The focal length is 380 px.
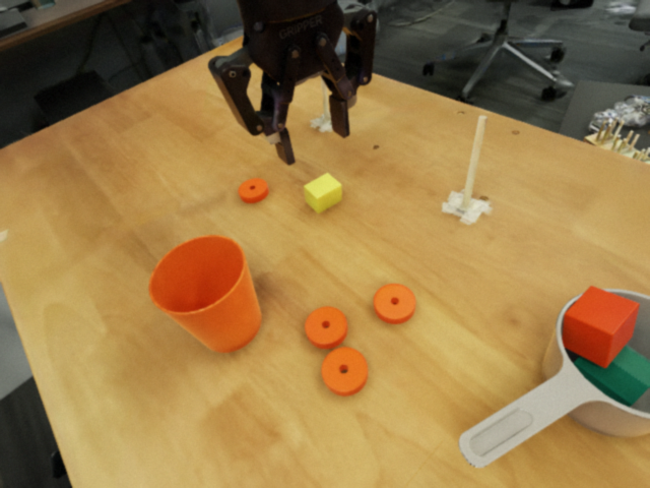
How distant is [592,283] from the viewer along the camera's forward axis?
333mm

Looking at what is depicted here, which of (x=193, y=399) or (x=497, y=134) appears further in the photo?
(x=497, y=134)

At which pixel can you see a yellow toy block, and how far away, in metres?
(323,197), 0.423 metres

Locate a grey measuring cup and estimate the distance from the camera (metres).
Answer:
[586, 400], 0.220 metres

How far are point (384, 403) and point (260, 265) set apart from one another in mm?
186

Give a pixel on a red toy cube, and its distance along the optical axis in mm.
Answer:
(602, 325), 231 mm

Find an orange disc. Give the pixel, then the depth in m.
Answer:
[348,387], 0.294 m

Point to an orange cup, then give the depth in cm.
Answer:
(190, 282), 33.9 cm

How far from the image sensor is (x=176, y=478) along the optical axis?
28.0 cm

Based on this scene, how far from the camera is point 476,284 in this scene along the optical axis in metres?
0.349

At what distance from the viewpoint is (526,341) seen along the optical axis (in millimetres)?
308

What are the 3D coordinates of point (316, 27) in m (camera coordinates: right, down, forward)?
(-0.007, -0.164, 0.290)

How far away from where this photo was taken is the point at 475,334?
318mm

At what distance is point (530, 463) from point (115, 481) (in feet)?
0.971

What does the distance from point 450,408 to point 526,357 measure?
0.245 feet

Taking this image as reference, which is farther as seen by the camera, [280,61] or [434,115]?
[434,115]

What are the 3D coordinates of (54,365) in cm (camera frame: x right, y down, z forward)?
(-25.4, 11.4, 35.9)

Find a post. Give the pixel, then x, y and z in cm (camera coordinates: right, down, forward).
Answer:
(458,204), at (14.4, -4.2, 41.2)

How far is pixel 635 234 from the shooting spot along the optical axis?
0.359 meters

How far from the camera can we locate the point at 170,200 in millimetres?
498

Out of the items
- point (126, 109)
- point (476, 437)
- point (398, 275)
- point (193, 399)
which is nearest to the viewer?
point (476, 437)

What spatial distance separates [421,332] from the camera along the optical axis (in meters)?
0.326

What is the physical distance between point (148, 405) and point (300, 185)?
0.287m
